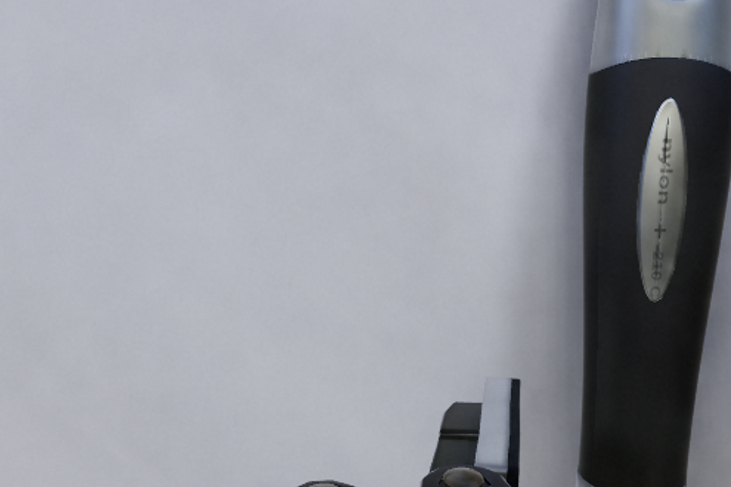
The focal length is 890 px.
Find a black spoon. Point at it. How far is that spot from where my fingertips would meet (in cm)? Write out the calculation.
Where the fingertips would meet: pixel (666, 426), depth ~ 17.0 cm
Black spoon: pixel (683, 111), depth ~ 16.5 cm
Forward = object depth - fingertip depth = 16.5 - 17.0 = -0.5 cm
Right of the fingertips ~ 0.2 cm
Down from the fingertips ~ -5.9 cm
Distance = sqrt(forward**2 + right**2 + down**2) = sqrt((-0.5)**2 + 0.2**2 + (-5.9)**2) = 5.9 cm
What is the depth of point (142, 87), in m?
0.193
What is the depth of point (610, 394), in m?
0.180
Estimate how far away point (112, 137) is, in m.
0.197
